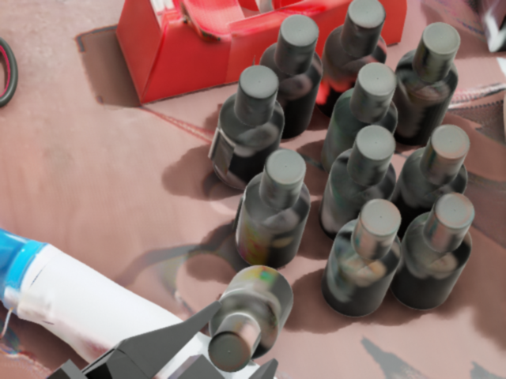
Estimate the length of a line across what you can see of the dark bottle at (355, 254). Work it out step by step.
True size ≈ 3.5 cm
Edges: (332, 246), (396, 268)
Size in pixels = sqrt((396 - 332)^2 + (268 - 246)^2) = 68 px
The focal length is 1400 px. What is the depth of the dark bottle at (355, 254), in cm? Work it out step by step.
Distance from the camera = focal length * true size / size in pixels = 1400 * 3.5 / 68 = 72.1 cm
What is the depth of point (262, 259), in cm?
75.1
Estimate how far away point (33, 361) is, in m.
0.72
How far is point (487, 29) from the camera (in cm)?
84.7
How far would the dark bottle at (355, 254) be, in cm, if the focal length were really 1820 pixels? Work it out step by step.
Distance from the camera = focal length * true size / size in pixels = 1820 * 3.5 / 68 = 93.7 cm
